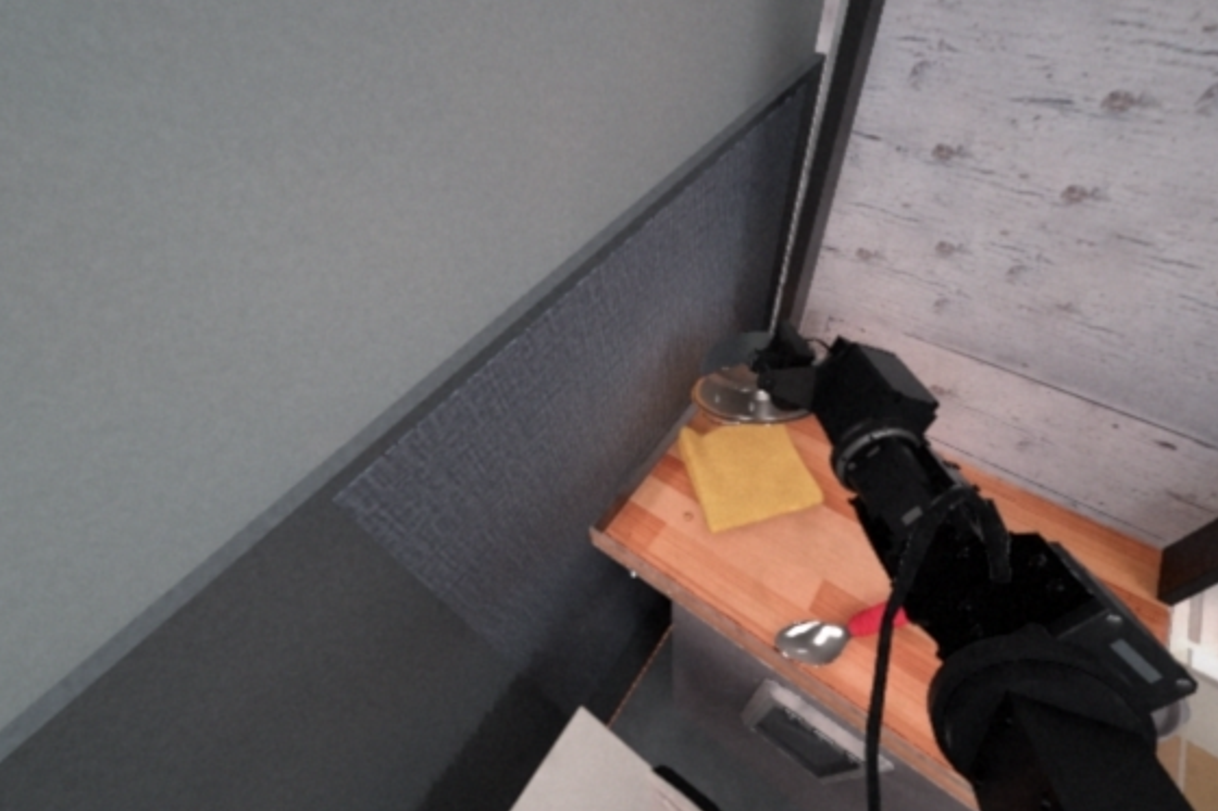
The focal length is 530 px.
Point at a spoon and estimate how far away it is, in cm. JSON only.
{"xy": [831, 642], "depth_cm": 40.7}
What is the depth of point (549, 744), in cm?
70.3
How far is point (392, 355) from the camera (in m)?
0.228
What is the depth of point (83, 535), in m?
0.162
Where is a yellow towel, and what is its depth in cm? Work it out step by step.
Pixel: (716, 464)
Endpoints: (691, 482), (798, 452)
Span in pixels = √((798 − 691)² + (482 − 452)²) = 111 px
Actual span ≈ 10.7 cm
Distance from the camera = focal length × actual span / span in pixels = 530 × 10.7 / 111 = 51.1 cm
